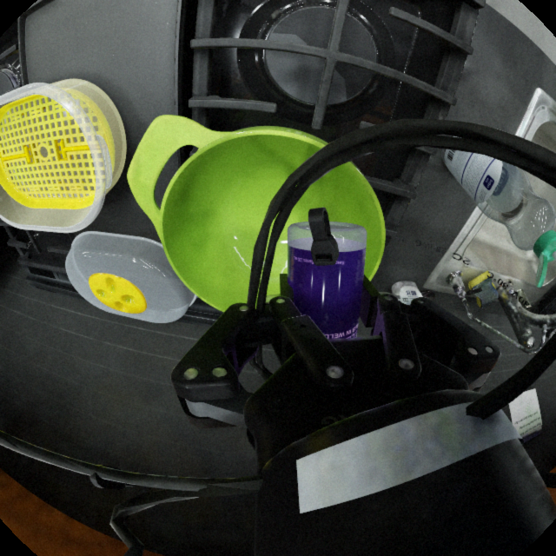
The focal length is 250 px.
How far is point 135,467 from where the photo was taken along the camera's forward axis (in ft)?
0.889

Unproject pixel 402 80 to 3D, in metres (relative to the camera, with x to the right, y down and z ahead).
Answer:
(0.108, -0.170, 0.153)

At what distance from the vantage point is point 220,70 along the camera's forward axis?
210mm

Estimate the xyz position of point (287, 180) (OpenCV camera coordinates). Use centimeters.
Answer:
(0.3, -3.4, 8.3)

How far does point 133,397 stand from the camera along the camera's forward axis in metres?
0.347

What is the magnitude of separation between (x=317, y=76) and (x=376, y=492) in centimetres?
28.1

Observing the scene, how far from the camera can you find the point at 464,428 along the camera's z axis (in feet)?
0.102

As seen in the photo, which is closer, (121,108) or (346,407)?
(346,407)

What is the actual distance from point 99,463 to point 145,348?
231mm

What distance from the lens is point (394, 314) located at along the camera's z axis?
10.5 centimetres

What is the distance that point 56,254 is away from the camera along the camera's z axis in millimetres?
387

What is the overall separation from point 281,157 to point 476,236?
1.991ft

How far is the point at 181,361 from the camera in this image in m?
0.085

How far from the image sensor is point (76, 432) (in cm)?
27.7

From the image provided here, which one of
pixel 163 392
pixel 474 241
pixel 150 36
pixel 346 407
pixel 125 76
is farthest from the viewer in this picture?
pixel 474 241

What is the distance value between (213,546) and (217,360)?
0.389 m

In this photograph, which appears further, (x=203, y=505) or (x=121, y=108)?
(x=203, y=505)
